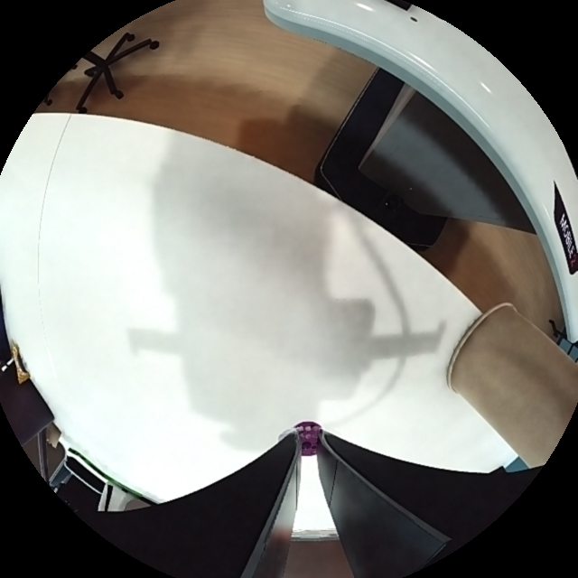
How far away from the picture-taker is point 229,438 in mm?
127

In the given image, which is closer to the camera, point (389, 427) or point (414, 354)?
point (414, 354)

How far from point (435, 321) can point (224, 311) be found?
0.11 meters

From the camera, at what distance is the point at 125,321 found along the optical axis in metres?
0.10

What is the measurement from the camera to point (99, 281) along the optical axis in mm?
91

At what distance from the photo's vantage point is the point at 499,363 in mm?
67

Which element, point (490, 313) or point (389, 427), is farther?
point (389, 427)

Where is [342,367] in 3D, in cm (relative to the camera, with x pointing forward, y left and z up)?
(10.3, -2.8, -4.0)

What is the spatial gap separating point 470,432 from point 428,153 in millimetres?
450

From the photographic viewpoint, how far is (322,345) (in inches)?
3.89

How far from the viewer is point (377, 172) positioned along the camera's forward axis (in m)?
0.52

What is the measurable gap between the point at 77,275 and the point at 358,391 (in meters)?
0.19

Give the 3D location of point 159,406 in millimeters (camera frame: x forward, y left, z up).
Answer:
(120, 95, -86)

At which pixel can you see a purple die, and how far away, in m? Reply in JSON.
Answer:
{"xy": [307, 441], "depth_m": 0.069}

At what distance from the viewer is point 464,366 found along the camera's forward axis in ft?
0.30

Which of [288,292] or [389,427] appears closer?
[288,292]

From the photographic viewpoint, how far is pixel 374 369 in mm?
104

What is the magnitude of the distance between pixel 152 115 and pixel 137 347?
114.4 cm
